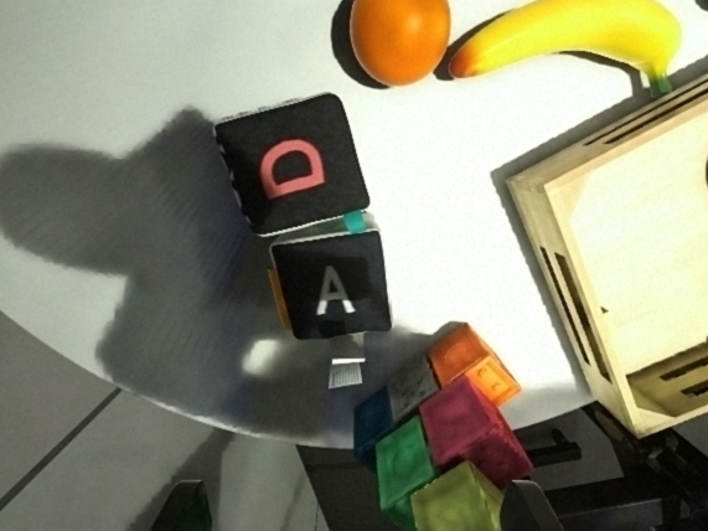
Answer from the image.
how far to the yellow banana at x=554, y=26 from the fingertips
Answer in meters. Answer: Roughly 0.274 m
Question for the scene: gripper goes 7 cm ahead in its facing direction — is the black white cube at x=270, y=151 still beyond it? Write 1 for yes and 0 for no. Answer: 1
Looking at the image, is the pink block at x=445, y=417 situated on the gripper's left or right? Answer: Right
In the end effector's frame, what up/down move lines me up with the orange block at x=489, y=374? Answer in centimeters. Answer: Down: 9.5 cm
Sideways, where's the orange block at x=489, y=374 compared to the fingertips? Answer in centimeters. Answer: Right: 12.0 cm
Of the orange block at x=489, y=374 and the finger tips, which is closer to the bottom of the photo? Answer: The finger tips
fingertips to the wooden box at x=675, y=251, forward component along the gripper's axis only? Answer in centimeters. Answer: Roughly 18.4 cm
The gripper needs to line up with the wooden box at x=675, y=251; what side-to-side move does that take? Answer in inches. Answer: Right: 12.3 in
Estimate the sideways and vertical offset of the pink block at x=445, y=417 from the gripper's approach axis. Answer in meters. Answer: Right: 0.073 m; down: 0.110 m
